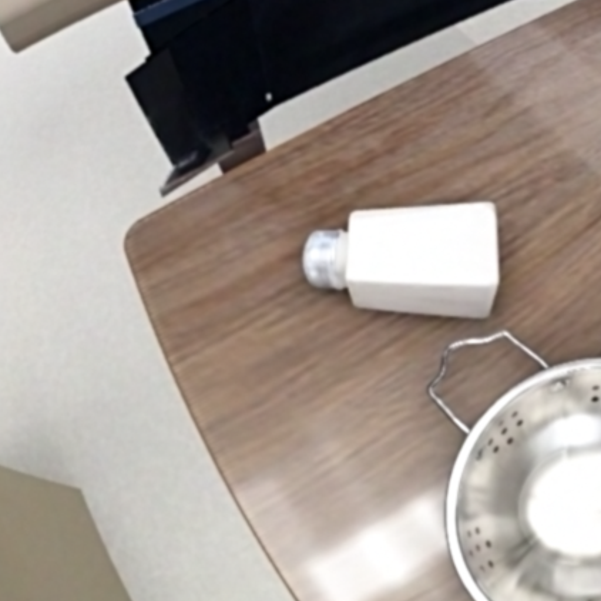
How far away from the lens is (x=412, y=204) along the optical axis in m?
0.24

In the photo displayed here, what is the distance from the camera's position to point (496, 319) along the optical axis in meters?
0.21

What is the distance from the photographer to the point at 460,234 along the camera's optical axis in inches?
7.68

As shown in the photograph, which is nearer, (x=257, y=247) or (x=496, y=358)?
(x=496, y=358)

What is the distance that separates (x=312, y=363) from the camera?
0.22 metres

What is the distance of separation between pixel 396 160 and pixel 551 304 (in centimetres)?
10.2

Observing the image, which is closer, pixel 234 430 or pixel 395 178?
pixel 234 430

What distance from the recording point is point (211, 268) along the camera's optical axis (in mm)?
251

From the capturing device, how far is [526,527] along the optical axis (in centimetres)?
17.6

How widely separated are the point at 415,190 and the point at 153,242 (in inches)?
5.08

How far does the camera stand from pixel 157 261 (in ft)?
0.84

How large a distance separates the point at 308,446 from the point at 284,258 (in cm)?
8.4

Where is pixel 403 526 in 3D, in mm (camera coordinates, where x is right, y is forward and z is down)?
(34, 192, 86)

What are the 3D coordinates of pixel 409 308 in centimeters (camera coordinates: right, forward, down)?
(4.3, 21.7, 0.4)

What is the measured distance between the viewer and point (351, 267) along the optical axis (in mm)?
205

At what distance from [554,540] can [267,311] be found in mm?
146

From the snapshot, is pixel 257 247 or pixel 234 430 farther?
pixel 257 247
